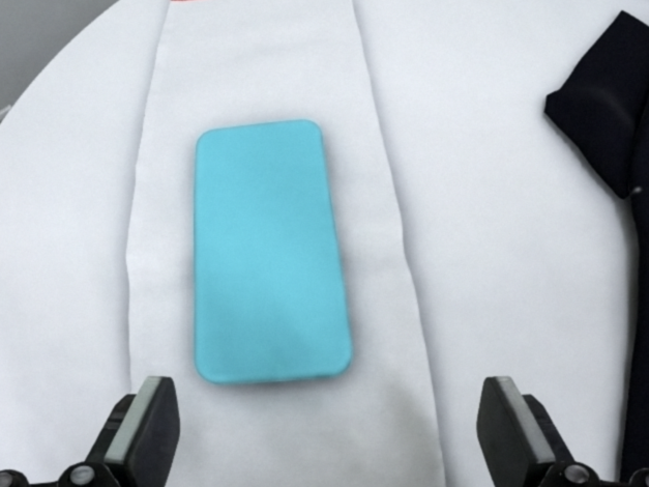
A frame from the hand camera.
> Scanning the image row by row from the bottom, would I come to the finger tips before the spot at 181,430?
No.
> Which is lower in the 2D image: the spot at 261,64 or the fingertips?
The fingertips are lower in the 2D image.
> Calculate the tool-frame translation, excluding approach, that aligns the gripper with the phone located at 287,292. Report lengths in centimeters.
Move the gripper 1.9 cm to the left and 1.0 cm down.
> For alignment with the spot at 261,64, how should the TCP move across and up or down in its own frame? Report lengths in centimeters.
The in-plane displacement from the gripper axis to the spot at 261,64 amounts to 4.3 cm to the left and 9.1 cm up.
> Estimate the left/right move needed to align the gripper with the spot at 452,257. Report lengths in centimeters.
Close to 6.3 cm to the right.
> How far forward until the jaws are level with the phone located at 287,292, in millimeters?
About 81 mm.
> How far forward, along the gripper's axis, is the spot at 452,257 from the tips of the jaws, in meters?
Approximately 0.109 m.
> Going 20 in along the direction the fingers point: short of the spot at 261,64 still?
No
